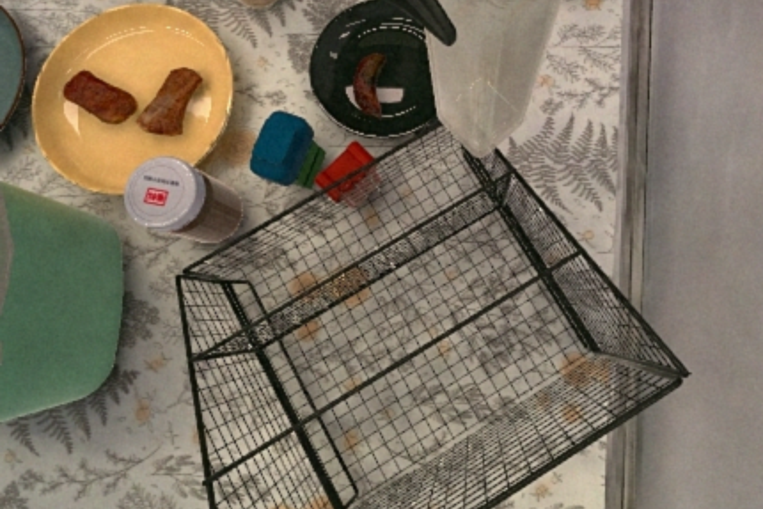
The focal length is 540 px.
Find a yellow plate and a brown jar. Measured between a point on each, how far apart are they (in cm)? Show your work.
Yellow plate: at (119, 45), depth ≈ 56.8 cm
Brown jar: at (213, 227), depth ≈ 48.8 cm
Difference in the image plane ≈ 23.2 cm
Depth difference = 56.8 - 48.8 = 8.0 cm
Distance = √(difference in the image plane² + depth difference²) = √(23.2² + 8.0²) = 24.5 cm
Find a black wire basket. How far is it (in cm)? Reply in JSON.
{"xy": [655, 368], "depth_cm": 30.9}
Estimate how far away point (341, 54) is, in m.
0.559
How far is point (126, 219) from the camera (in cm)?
53.6
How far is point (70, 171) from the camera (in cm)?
52.6
